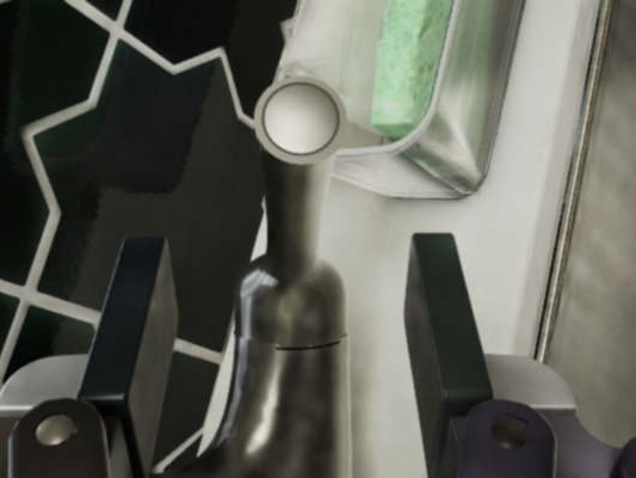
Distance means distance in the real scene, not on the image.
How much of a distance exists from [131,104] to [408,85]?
120mm

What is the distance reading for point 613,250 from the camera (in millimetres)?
330

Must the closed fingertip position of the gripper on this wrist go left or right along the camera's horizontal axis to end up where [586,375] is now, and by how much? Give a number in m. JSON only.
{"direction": "right", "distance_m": 0.113}

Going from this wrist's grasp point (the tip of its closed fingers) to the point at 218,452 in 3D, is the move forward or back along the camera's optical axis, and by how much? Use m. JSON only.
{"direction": "forward", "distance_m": 0.089}

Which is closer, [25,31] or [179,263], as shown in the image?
[25,31]

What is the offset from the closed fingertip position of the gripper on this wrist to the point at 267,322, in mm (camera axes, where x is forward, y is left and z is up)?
(92, 10, -19)

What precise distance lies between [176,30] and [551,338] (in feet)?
0.639

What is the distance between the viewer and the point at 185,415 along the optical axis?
0.338 m

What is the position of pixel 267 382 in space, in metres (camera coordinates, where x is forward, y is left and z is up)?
(0.235, 0.015, -0.044)

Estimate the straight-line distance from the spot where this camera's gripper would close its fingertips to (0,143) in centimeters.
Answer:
16.6

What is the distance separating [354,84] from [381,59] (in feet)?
0.167

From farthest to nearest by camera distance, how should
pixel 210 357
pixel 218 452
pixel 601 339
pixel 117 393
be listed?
1. pixel 210 357
2. pixel 601 339
3. pixel 218 452
4. pixel 117 393

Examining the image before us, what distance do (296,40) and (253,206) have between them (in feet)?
0.305

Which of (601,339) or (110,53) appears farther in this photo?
(601,339)

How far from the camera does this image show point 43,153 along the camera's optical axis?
27.9 centimetres

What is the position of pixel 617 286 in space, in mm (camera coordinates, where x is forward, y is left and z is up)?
(334, -128, -20)

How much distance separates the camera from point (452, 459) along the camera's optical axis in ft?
0.347

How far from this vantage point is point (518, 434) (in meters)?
0.098

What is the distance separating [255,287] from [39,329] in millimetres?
96

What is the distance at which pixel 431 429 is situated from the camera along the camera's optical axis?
0.380 ft

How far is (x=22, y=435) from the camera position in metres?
0.097

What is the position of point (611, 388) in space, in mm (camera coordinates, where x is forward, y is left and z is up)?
(332, -125, -64)

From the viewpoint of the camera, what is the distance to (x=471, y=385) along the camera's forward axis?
10.7 centimetres

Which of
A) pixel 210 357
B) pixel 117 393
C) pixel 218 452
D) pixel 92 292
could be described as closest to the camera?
pixel 117 393

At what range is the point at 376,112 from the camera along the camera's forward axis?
25.0 cm

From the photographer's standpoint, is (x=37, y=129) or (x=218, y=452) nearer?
(x=218, y=452)

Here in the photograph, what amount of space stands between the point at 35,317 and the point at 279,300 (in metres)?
0.103
